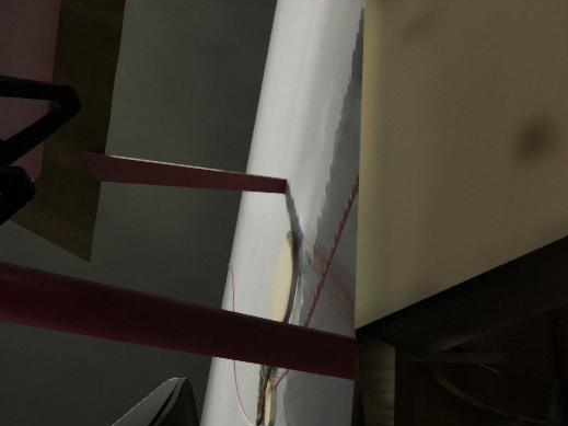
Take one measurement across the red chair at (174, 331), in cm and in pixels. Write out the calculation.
Real size ≈ 4.4 cm
Opposite edges: (171, 349), (181, 300)
Size in the image = √((181 − 171)² + (349 − 300)²) = 50 px
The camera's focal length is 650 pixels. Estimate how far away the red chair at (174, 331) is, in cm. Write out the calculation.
Distance from the camera = focal length × real size / size in the image = 650 × 4.4 / 50 = 57.2 cm
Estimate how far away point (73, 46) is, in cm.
115.2
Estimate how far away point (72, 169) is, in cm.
120.3
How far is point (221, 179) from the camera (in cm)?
141.8
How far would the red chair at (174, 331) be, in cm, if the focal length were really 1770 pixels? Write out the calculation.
Distance from the camera = focal length × real size / size in the image = 1770 × 4.4 / 50 = 155.8 cm
